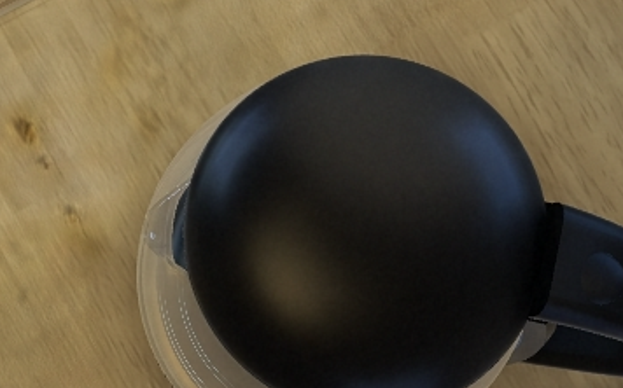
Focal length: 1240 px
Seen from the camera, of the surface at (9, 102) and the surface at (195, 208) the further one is the surface at (9, 102).
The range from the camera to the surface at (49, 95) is 59cm.
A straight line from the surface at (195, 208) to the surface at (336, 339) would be 6cm long.
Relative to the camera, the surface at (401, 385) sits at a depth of 37cm.
